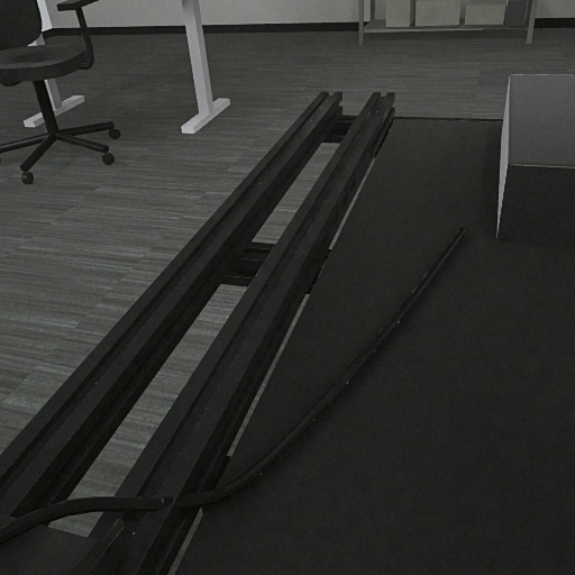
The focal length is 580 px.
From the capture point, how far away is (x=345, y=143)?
2.086 ft

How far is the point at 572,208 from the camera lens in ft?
1.483

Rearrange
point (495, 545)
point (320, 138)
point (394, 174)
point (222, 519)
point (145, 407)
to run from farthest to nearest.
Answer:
point (145, 407), point (320, 138), point (394, 174), point (222, 519), point (495, 545)

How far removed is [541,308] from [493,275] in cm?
4.9

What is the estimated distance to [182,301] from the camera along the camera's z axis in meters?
0.413

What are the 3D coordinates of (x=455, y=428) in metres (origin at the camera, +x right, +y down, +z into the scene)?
(0.093, 0.078, 0.325)

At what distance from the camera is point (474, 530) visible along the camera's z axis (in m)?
0.273

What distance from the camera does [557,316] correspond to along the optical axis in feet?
1.314

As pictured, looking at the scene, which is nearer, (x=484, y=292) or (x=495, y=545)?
(x=495, y=545)

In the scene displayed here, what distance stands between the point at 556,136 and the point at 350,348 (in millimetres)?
266

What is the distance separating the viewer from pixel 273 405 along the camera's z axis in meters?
0.349

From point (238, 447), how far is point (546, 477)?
0.160m

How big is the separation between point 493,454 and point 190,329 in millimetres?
1391

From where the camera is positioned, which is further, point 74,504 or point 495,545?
point 495,545

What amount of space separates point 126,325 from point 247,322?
0.080 meters

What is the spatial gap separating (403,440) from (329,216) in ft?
0.760

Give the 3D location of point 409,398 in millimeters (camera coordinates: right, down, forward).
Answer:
(72, 66, 347)

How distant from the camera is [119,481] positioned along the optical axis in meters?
1.227

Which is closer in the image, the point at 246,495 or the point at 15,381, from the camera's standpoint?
the point at 246,495

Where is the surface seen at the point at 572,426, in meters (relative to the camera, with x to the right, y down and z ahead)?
(0.156, 0.076, 0.320)

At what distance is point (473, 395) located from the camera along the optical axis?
34.4 cm

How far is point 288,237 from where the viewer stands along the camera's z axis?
1.543 ft

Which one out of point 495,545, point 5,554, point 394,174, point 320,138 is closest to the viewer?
point 5,554
